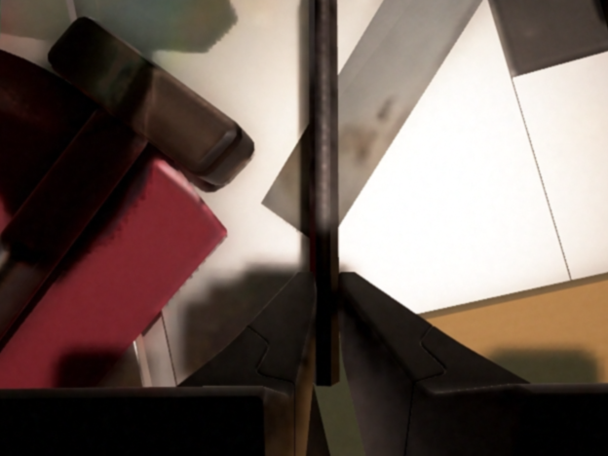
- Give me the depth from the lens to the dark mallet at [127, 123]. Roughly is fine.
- 16cm.
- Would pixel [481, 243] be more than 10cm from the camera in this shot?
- yep
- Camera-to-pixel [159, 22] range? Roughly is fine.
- It's roughly 19cm from the lens.
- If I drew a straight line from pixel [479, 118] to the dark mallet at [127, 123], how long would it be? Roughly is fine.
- Roughly 14cm.
